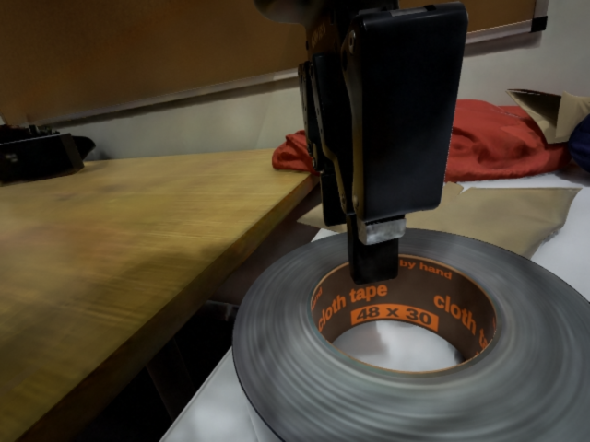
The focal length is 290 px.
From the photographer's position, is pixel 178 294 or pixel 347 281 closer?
pixel 347 281

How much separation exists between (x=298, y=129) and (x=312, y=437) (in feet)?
2.521

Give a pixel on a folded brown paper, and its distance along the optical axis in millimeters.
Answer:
[544, 107], 415 millimeters

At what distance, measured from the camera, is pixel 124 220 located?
42.6 cm

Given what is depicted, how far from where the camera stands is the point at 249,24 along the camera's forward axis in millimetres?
709

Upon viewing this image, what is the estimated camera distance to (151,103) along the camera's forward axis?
907 mm

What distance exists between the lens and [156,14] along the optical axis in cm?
78.4

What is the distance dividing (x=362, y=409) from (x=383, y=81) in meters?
0.095

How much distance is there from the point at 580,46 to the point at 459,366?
732 millimetres

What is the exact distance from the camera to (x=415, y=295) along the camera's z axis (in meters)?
0.169

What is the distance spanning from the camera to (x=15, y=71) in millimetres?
1071

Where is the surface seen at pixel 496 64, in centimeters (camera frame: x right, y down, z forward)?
(40.2, -31.2, 58.3)

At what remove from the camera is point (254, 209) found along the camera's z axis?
396 mm

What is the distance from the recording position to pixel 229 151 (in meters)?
0.888

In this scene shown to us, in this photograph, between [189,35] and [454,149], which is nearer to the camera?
[454,149]

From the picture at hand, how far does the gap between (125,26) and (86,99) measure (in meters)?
0.324

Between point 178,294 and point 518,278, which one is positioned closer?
point 518,278

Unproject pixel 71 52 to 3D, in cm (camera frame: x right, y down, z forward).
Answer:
(-72.1, -54.3, 94.2)
